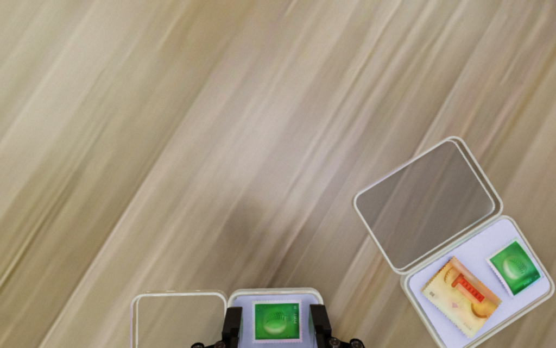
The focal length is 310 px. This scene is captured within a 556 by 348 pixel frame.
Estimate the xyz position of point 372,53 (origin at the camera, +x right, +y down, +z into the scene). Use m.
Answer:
(0.062, -0.080, 0.206)

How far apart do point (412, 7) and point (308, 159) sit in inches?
4.90

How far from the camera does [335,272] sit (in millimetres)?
197

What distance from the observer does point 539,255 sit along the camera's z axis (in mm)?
201

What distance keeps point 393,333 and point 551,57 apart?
21.0cm

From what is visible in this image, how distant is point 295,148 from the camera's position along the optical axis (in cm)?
20.1

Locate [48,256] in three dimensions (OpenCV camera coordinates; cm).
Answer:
(-14.3, 5.1, 19.4)

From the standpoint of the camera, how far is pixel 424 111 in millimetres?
205

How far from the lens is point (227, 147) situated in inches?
7.90

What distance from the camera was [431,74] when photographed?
0.676ft

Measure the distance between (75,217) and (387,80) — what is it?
0.219 m

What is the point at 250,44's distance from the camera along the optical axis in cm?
20.5

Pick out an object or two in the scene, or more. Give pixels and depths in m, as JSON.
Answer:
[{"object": "hinged plastic container", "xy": [406, 221], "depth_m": 0.198}, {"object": "green stamp", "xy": [273, 322], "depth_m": 0.186}, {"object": "orange stamp", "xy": [458, 298], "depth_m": 0.188}]

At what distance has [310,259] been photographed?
0.648 feet

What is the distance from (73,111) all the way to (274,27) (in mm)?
141
